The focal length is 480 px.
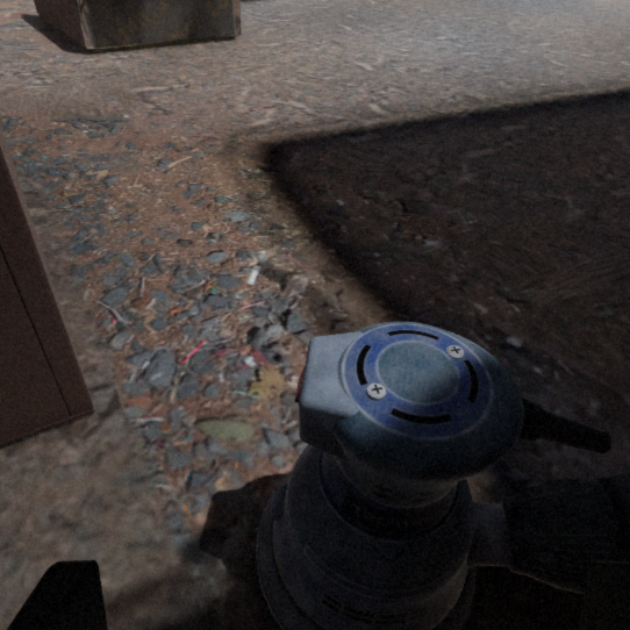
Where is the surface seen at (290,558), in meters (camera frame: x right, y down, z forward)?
(-0.012, 0.118, 0.237)

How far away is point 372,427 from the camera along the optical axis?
0.163 meters

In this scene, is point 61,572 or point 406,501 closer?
point 61,572

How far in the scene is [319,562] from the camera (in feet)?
0.704

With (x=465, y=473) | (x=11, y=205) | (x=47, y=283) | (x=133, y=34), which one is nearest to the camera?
(x=465, y=473)

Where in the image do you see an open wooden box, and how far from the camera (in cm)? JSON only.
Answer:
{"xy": [87, 11], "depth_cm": 88.5}

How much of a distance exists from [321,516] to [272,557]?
0.066m

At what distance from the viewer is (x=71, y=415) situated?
32.6 cm

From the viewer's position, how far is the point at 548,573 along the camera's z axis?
23.1 centimetres

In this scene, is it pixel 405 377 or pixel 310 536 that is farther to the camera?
pixel 310 536

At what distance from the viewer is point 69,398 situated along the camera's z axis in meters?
0.316

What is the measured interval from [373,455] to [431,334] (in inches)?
2.28

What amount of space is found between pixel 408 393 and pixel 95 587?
111 mm

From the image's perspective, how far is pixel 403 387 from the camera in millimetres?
172

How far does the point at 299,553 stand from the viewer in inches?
8.91

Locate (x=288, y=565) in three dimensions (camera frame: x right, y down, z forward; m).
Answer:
(-0.012, 0.122, 0.239)

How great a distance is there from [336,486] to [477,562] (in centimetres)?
9.7

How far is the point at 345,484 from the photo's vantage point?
19.8 cm
